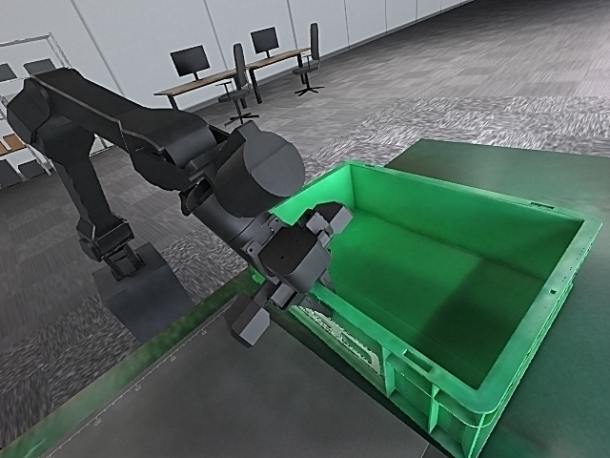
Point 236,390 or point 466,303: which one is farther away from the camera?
point 466,303

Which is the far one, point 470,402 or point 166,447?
point 166,447

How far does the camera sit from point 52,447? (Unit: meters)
0.333

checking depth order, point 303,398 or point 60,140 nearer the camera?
point 303,398

